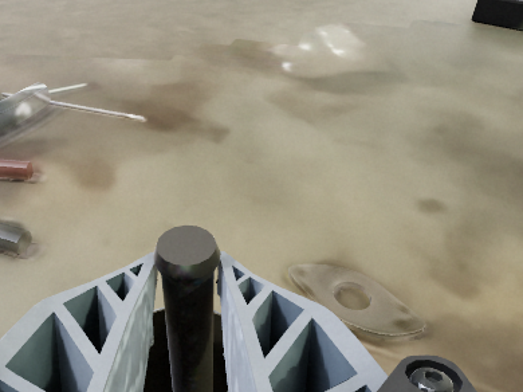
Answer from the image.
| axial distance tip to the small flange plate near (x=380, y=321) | 14.8 cm |
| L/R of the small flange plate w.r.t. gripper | right |
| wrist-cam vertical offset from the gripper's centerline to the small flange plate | 10.7 cm down |
